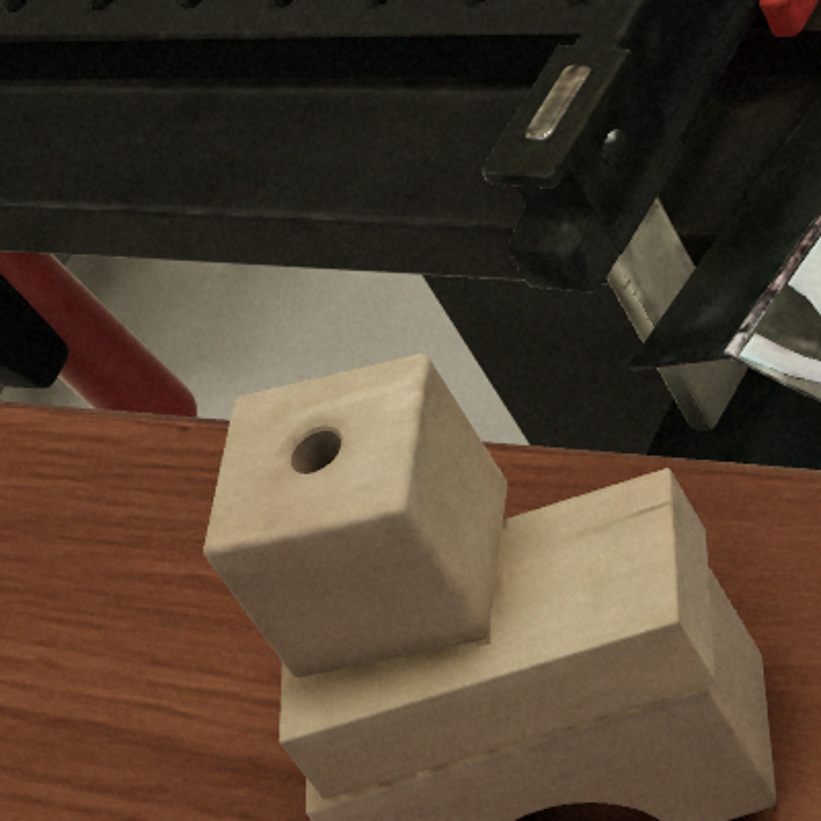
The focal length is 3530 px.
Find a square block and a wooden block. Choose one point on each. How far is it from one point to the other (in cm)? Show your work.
Square block: at (306, 551), depth: about 47.3 cm
Wooden block: at (641, 565), depth: about 48.2 cm
Gap across the image: about 4.5 cm
Depth gap = 48.2 - 47.3 = 0.9 cm
Total distance = sqrt(gap across the image^2 + depth gap^2) = sqrt(4.5^2 + 0.9^2) = 4.6 cm
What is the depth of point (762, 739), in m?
0.51
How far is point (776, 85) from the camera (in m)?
0.68
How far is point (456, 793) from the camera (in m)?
0.50
